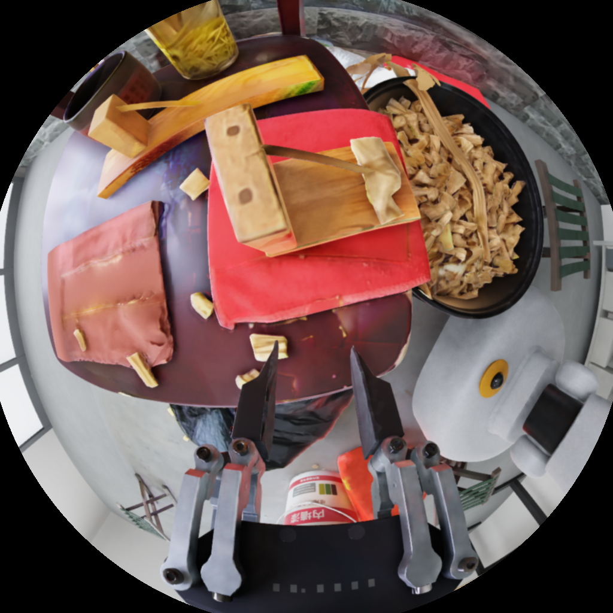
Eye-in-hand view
what depth is the crumpled beige strip at (388, 184) at
Use cm. -> 10.7
What is the distance between the small wooden stand at (323, 203) and the pink cloth at (90, 286), measured point to point, in cm? -> 24.2
From this vantage point, how far off is the small wooden stand at (323, 203), in cm? -> 12.4
